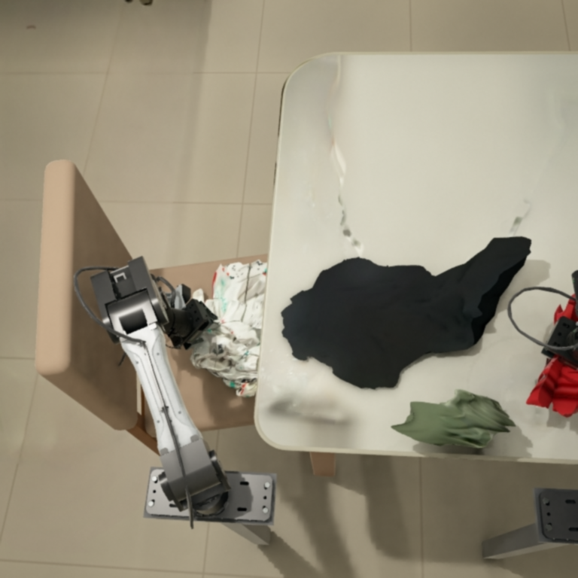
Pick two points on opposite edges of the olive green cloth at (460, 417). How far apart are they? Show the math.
Actual size ≈ 17.3 cm
Edges: (408, 415), (511, 420)
Apparent size = sqrt((511 - 408)^2 + (420 - 415)^2) = 103 px
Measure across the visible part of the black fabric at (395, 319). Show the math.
Actual size ≈ 40.1 cm
Edges: (283, 335), (497, 305)
Apparent size = sqrt((497 - 283)^2 + (335 - 305)^2) = 216 px
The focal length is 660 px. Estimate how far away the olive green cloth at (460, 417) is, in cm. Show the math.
Depth = focal length * actual size / apparent size = 660 * 17.3 / 103 = 110.9 cm
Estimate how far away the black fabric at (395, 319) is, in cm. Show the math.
Depth = focal length * actual size / apparent size = 660 * 40.1 / 216 = 122.5 cm
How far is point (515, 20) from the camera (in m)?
2.580
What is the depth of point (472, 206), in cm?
133.5
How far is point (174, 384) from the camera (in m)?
0.991
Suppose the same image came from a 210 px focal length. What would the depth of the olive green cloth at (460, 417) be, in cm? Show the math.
Depth = focal length * actual size / apparent size = 210 * 17.3 / 103 = 35.3 cm
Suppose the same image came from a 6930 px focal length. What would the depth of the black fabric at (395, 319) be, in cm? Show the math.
Depth = focal length * actual size / apparent size = 6930 * 40.1 / 216 = 1286.5 cm
